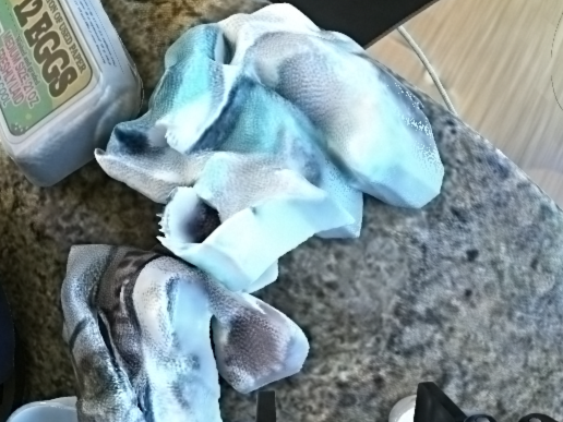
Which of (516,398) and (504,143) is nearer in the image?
(516,398)

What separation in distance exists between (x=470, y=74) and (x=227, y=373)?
4.101 ft

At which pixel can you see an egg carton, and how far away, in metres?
[36, 10], 0.216 metres

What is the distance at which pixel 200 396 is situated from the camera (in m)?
0.246

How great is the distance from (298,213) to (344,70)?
91mm

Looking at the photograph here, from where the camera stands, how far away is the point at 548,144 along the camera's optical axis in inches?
45.97

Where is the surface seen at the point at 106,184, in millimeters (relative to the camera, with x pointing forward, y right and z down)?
(281, -129, -23)

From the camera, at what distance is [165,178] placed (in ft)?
0.734

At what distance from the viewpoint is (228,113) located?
22.8 cm

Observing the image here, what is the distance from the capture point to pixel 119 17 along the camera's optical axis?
0.282 metres

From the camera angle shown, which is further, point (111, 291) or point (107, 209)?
point (107, 209)

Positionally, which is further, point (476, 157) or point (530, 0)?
point (530, 0)

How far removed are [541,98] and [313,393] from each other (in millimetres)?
1366

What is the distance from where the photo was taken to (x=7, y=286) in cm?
27.9

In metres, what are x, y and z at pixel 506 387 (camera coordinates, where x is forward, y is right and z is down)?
(0.280, 0.195, 0.140)

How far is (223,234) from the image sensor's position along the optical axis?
17.5 cm

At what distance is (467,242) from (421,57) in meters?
0.316

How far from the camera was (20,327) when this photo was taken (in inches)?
10.97
